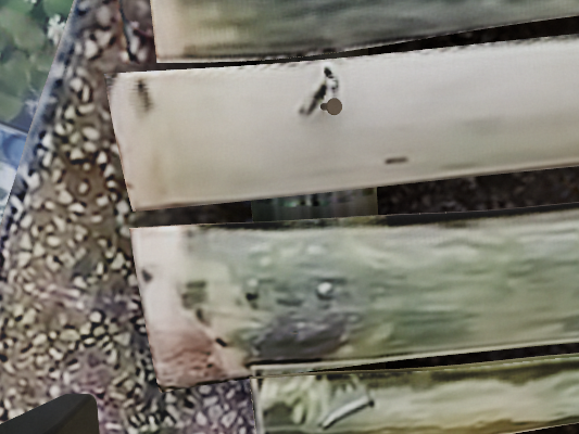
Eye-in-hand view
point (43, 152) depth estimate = 21.4 cm
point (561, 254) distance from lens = 20.2 cm
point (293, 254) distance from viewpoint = 19.6 cm
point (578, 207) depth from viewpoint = 20.3 cm
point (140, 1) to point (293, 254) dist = 8.3 cm
